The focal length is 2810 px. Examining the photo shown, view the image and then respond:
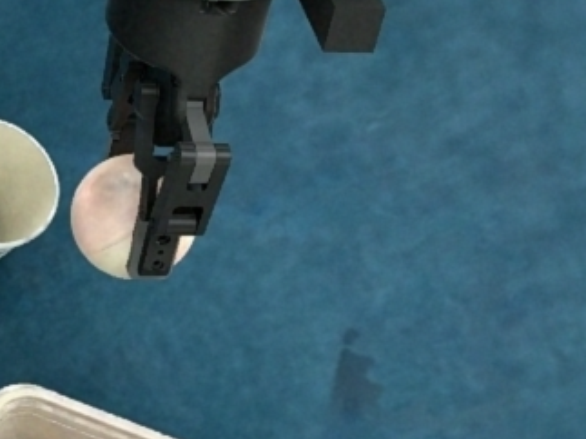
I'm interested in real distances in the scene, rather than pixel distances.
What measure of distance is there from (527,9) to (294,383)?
302 millimetres

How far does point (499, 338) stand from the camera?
1647 millimetres

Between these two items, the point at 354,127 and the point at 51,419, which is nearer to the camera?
the point at 51,419

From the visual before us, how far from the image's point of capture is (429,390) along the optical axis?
5.308 feet

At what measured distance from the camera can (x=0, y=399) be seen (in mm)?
1458

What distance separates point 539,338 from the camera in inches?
65.22

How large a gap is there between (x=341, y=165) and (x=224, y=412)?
17.5 cm

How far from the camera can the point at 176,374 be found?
1564 millimetres

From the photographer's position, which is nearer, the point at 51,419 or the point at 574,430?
the point at 51,419

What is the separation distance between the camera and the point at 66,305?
1554 mm

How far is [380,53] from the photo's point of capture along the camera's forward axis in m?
1.684

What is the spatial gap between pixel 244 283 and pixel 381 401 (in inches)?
4.08

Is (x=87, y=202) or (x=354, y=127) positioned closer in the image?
(x=87, y=202)

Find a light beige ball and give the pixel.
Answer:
(115, 187)

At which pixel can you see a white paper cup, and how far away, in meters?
[15, 193], 1.526 meters

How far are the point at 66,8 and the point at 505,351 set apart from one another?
1.065 feet

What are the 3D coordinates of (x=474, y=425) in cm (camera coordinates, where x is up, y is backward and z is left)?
(-11.9, -162.1, -10.5)

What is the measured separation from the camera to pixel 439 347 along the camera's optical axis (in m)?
1.630

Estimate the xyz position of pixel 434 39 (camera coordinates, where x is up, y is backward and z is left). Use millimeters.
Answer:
(109, -1701, -86)
